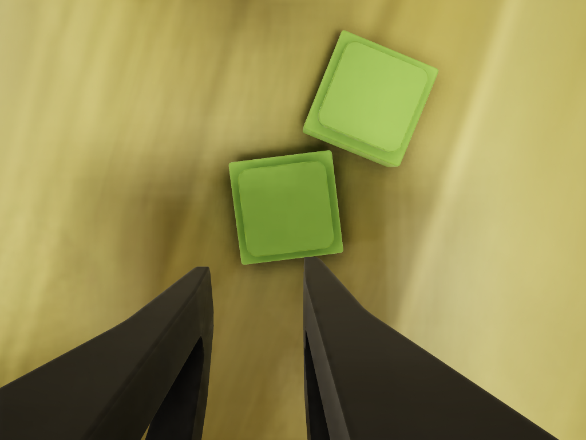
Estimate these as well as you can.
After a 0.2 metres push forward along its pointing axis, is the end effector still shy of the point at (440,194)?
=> no
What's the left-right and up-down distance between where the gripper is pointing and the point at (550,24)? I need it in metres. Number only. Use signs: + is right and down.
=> [0.092, -0.027]
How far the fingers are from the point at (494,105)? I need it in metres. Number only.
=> 0.121
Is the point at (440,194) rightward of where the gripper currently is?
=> yes
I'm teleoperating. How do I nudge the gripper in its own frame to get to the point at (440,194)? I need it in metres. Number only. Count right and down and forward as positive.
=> [0.057, 0.023, 0.082]
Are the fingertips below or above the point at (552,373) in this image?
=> above
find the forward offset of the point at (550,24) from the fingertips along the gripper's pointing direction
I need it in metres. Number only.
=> 0.108
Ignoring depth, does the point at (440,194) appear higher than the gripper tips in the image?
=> yes
